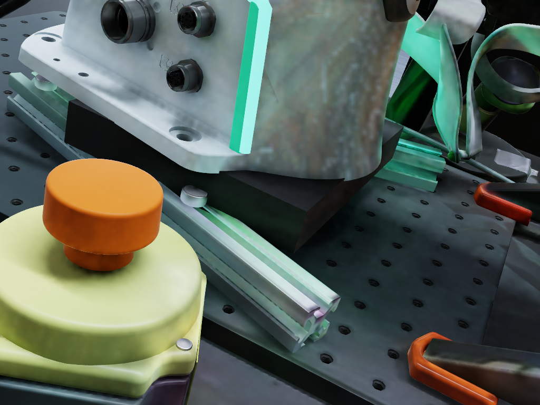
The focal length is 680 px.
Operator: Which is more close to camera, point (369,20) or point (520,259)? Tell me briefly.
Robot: Looks like point (369,20).
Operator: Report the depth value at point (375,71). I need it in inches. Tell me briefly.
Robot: 13.9 inches.
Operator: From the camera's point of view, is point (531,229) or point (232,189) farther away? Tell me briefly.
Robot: Farther: point (531,229)
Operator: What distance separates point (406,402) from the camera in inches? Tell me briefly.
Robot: Maybe 11.5 inches.
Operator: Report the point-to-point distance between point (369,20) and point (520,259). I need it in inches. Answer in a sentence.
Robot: They're about 8.7 inches apart.
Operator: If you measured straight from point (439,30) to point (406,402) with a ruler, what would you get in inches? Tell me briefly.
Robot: Roughly 9.7 inches.
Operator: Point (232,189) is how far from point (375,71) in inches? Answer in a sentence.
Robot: It comes to 3.8 inches.
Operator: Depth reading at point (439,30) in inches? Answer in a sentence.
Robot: It's 17.0 inches away.
